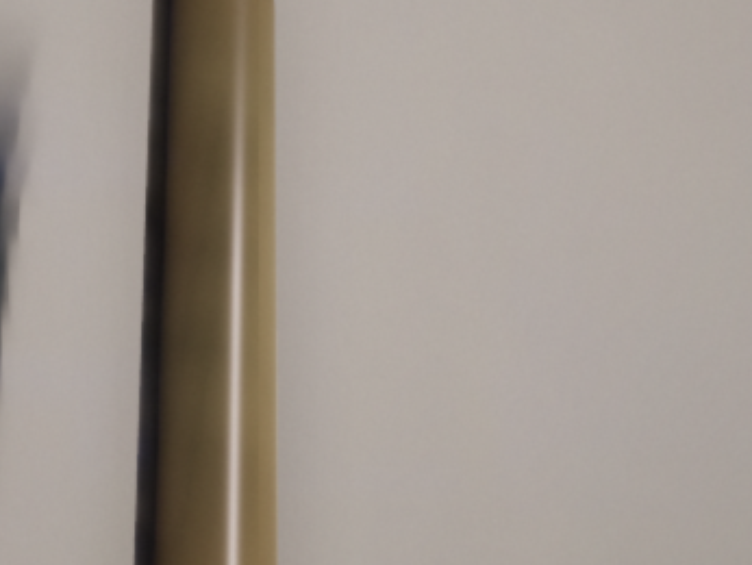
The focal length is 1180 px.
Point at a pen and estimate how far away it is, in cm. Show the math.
Pixel: (194, 300)
Edge pixels: (141, 341), (278, 341)
Apparent size = 278 - 141 = 137 px
Actual size ≈ 1.0 cm
Depth = focal length * actual size / apparent size = 1180 * 1.0 / 137 = 8.6 cm
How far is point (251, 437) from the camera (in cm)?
8.5
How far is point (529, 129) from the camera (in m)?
0.131
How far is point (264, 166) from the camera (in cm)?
9.3
